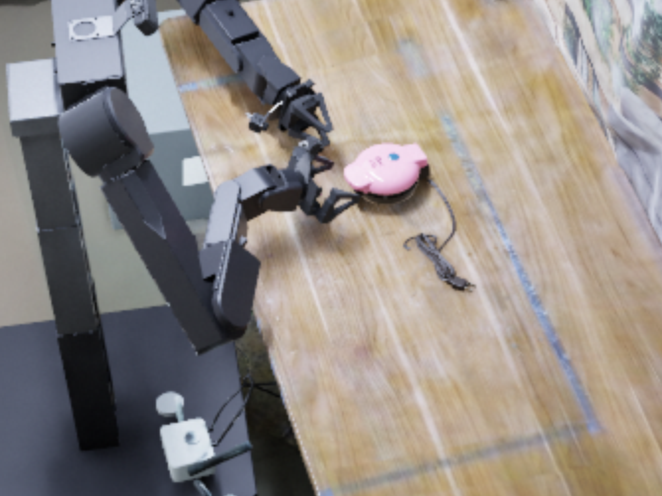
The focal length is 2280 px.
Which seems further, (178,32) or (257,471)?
(257,471)

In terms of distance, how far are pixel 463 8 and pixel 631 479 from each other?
4.026ft

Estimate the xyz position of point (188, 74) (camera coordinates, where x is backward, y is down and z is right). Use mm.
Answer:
(-4477, -341, -279)

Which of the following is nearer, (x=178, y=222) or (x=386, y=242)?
(x=178, y=222)

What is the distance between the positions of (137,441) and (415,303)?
866mm

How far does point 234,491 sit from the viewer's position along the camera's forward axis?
4.53 metres

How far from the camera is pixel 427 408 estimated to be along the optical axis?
12.654 feet

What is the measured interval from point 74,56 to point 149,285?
57.22 inches

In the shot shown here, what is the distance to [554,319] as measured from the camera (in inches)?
156.86

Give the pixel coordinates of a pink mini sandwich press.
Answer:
(390, 174)

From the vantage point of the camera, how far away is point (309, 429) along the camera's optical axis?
3.84 meters

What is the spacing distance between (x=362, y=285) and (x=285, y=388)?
271 millimetres

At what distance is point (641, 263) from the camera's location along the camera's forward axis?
4.07 meters

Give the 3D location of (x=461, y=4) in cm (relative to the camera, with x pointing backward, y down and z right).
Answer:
(-458.4, -48.8, 26.2)

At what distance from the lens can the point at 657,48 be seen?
12.537 ft

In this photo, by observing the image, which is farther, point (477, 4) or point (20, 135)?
point (477, 4)

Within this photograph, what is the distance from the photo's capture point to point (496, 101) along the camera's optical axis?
438.1cm

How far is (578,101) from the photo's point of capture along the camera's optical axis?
14.338 ft
